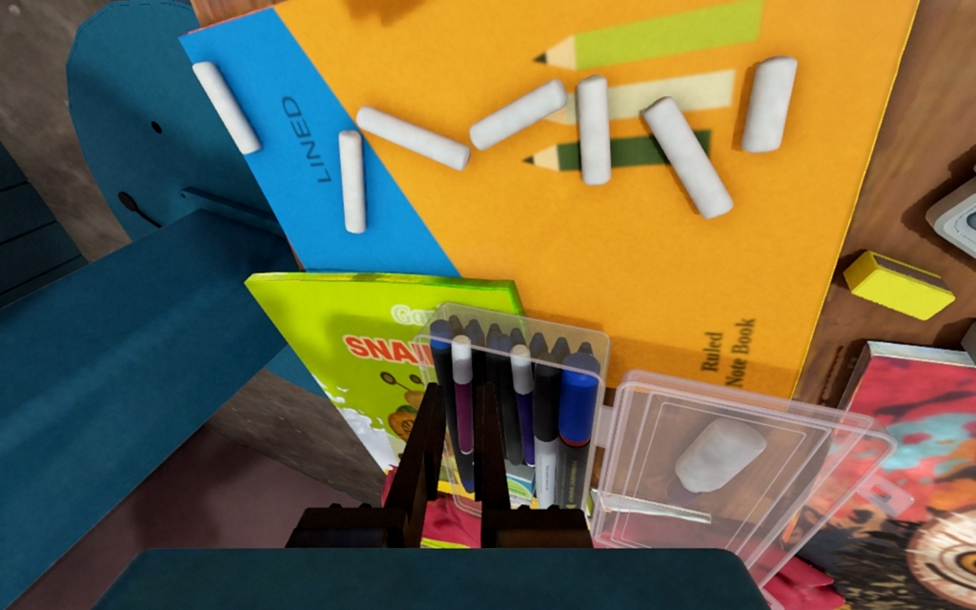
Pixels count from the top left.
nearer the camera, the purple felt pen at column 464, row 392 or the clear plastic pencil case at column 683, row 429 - The clear plastic pencil case.
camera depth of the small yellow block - 12.0 cm.
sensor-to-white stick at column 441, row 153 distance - 14.7 cm.
